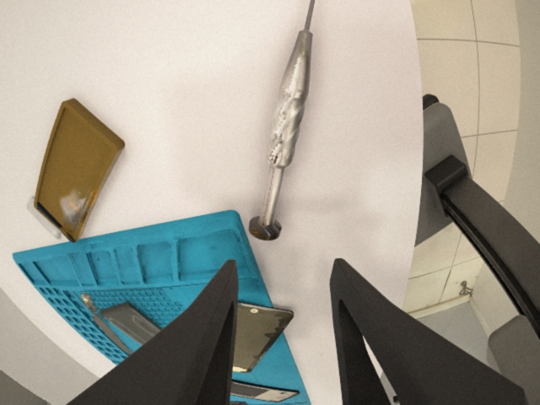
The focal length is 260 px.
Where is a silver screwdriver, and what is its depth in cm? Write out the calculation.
Position in the image: (281, 154)
Opposite edges: (273, 116), (300, 122)
Span in the image = √((300 - 273)² + (122 - 116)²) = 28 px
Real span ≈ 1.3 cm
Distance from the camera = focal length · real span / span in the image = 260 · 1.3 / 28 = 12.1 cm
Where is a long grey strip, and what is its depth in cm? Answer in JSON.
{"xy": [118, 341], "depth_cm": 25.9}
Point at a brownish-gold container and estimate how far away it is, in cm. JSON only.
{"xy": [71, 204], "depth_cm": 14.9}
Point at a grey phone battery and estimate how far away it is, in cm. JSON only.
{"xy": [133, 320], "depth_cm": 22.0}
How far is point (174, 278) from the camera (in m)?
0.181
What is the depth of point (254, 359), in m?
0.254
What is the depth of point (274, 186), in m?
0.133
